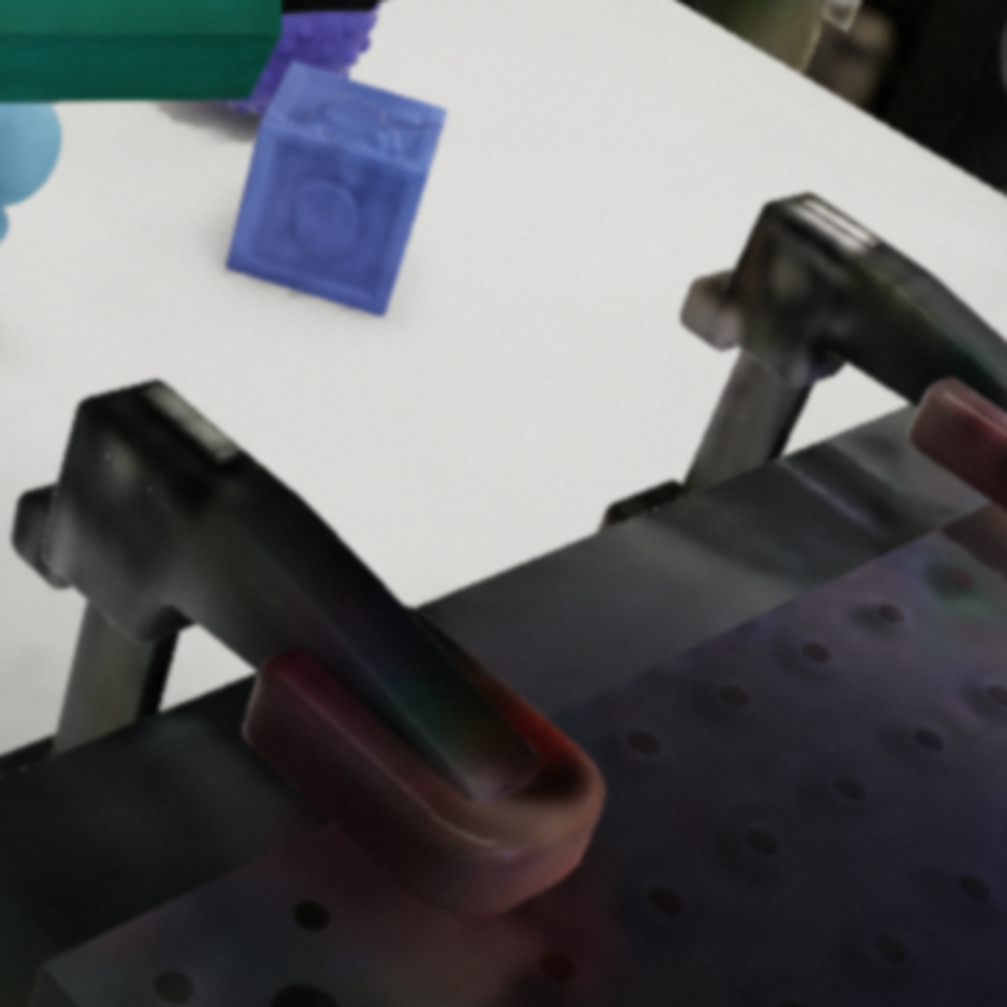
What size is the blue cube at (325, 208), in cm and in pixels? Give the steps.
Physical size ~ 7.3 cm
Edge pixels: (300, 292), (364, 84)
Size in the image = sqrt((364 - 300)**2 + (292 - 84)**2) = 218 px
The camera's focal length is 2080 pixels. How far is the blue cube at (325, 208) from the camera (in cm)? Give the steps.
Depth = focal length * physical size / size in the image = 2080 * 7.3 / 218 = 69.7 cm
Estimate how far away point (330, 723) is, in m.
0.29
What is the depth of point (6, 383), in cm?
58.8
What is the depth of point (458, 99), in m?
0.83
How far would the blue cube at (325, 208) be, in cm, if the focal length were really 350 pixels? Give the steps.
Depth = focal length * physical size / size in the image = 350 * 7.3 / 218 = 11.7 cm
